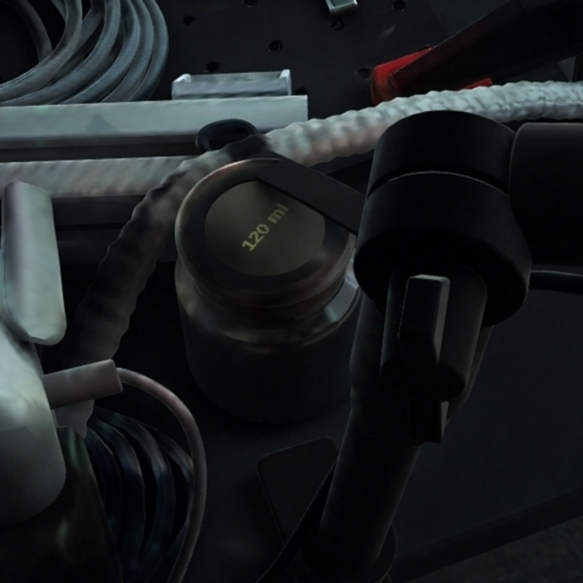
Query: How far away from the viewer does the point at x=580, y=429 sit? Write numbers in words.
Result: fifty-six centimetres
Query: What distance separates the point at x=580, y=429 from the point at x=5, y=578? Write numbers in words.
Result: twenty centimetres
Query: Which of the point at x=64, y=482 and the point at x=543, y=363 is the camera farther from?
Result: the point at x=543, y=363
